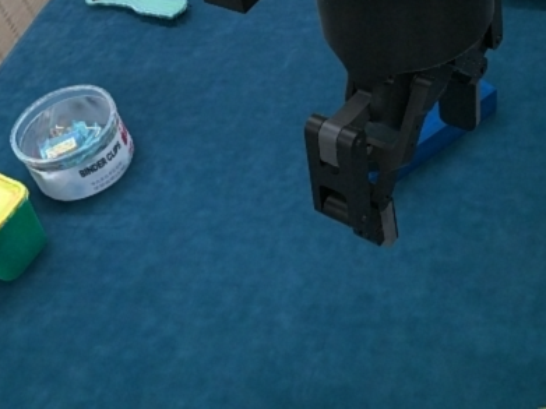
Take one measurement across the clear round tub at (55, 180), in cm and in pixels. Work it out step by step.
Actual size ≈ 10.1 cm
Opposite edges: (39, 188), (132, 141)
Apparent size = √((132 - 39)² + (188 - 141)²) = 104 px
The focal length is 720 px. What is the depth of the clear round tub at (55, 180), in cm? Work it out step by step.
Depth = focal length · actual size / apparent size = 720 · 10.1 / 104 = 69.9 cm
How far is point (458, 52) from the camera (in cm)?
29.8
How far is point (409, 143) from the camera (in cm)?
33.5
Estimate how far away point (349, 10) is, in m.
0.290
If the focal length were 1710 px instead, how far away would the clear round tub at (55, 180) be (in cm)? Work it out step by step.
Depth = focal length · actual size / apparent size = 1710 · 10.1 / 104 = 166.1 cm
